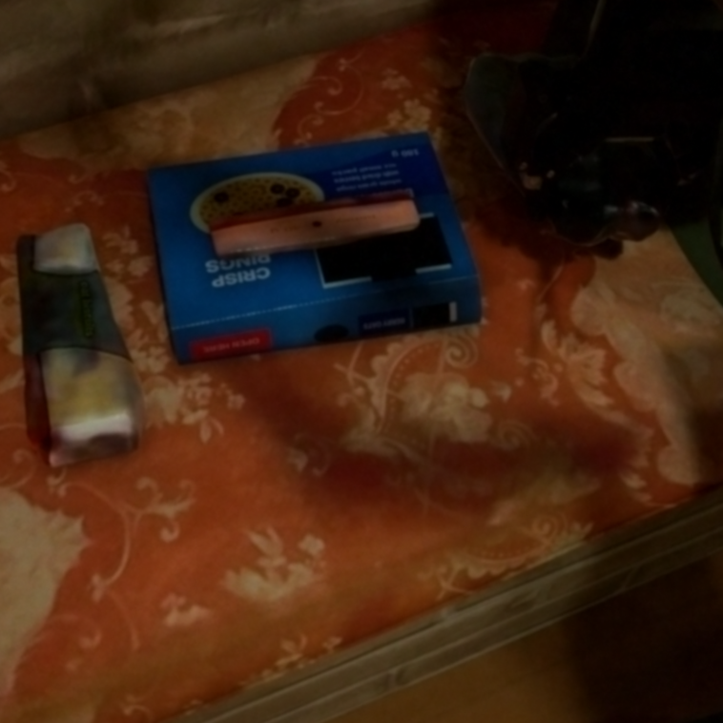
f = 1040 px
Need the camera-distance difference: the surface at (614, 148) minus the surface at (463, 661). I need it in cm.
-31.2 centimetres
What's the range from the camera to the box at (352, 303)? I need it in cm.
64.3 centimetres
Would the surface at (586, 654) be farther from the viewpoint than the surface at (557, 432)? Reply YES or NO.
YES
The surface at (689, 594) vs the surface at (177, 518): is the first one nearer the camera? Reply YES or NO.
NO
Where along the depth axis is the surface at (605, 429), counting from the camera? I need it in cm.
63.1 centimetres
